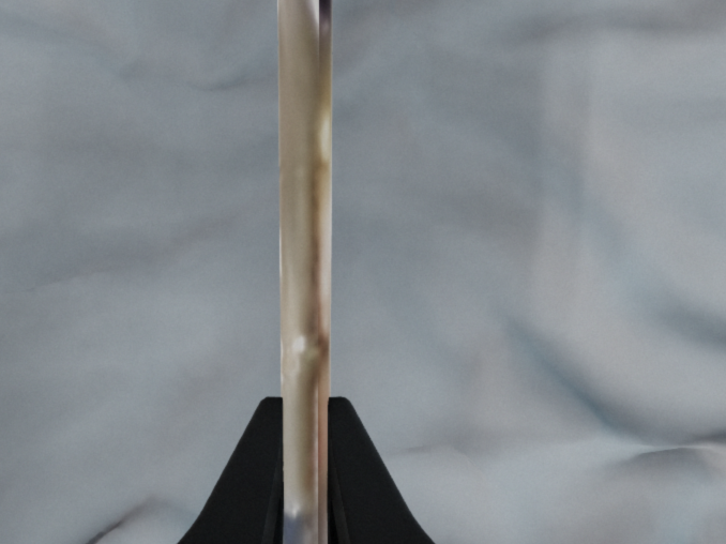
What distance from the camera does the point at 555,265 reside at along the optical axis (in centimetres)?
20.1

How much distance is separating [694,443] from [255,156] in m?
0.151

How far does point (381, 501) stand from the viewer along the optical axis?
75 millimetres

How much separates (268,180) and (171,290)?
4.4 centimetres

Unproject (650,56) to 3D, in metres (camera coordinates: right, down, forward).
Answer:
(0.084, -0.063, 0.209)

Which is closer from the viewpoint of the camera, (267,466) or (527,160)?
(267,466)

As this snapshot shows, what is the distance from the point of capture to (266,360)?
19.0cm

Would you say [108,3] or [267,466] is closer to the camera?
[267,466]

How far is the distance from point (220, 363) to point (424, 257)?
0.068 m

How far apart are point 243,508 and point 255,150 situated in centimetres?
14.3

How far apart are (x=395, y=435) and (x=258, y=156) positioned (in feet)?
0.301

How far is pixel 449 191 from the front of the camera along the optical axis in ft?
0.668

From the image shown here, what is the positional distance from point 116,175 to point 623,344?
0.156 m

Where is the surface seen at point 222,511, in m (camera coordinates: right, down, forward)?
(-0.016, 0.027, 0.072)

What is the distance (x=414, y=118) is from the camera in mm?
205

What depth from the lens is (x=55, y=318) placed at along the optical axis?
7.16 inches

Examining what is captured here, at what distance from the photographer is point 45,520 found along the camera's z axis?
0.576 feet

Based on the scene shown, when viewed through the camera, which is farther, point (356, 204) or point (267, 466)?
point (356, 204)

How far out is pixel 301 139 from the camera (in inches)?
3.83

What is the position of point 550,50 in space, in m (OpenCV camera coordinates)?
(0.055, -0.066, 0.210)

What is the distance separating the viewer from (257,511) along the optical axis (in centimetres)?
7.2
